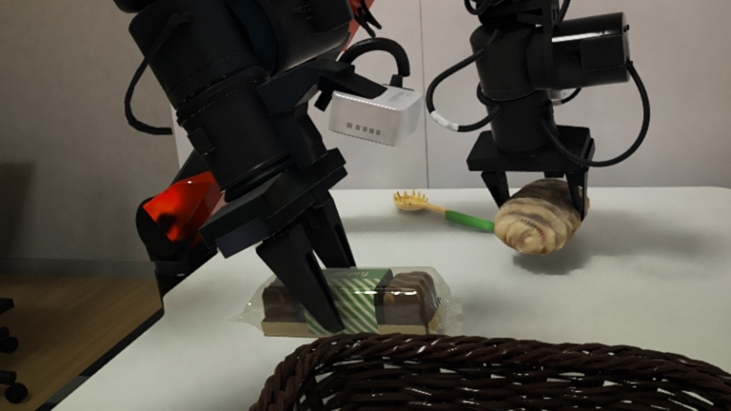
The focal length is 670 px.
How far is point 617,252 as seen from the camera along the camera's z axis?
0.681 m

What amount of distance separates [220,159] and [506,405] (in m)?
0.201

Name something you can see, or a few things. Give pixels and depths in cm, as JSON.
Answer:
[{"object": "spaghetti spoon", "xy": [407, 205], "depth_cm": 85.9}, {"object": "brown striped bread roll", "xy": [525, 214], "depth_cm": 62.9}]

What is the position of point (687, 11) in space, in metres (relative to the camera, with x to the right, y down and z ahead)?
(0.399, -0.240, 0.834)

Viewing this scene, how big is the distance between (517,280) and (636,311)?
11.4 cm

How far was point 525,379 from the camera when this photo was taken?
0.999 ft

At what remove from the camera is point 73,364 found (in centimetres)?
210.4

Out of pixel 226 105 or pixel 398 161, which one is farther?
pixel 398 161

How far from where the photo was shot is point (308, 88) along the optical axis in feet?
1.197

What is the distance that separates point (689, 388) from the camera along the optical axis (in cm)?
28.3

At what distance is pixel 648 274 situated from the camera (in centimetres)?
62.3

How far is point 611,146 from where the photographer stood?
901 millimetres

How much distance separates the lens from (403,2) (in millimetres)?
918

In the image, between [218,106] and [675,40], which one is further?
[675,40]

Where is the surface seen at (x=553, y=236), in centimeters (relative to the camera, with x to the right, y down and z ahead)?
(17.2, 2.8, 61.7)

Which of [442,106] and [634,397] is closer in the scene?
[634,397]

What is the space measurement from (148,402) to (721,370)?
0.364 metres

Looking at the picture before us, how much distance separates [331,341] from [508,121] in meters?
0.344
